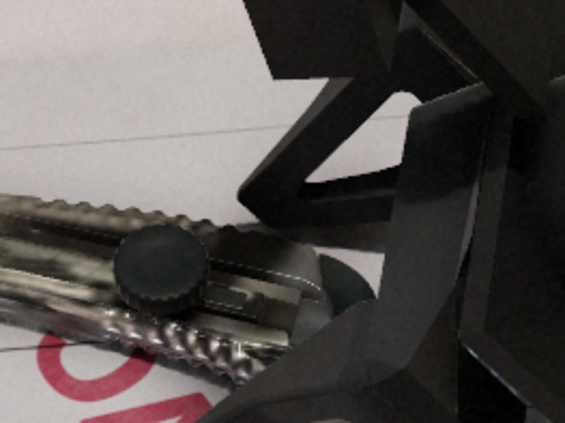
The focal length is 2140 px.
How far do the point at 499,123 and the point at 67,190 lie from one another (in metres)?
0.14

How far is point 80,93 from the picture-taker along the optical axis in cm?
55.3

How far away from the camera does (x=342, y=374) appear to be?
41.4 centimetres

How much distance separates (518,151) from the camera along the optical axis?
42.2cm

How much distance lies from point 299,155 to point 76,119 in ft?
0.25

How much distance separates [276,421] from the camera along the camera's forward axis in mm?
454

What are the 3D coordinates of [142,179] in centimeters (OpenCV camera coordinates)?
(-3.5, -0.8, 53.7)

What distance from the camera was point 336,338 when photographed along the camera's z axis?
42.4 centimetres

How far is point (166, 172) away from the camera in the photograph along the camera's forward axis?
0.54 meters

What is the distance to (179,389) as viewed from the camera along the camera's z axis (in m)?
0.50

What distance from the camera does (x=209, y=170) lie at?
538mm

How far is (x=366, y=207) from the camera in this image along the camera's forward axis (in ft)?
1.67

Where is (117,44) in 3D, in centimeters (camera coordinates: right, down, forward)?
(-4.4, -4.4, 57.0)

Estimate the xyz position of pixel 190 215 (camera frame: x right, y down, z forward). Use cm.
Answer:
(-2.3, 0.1, 53.0)
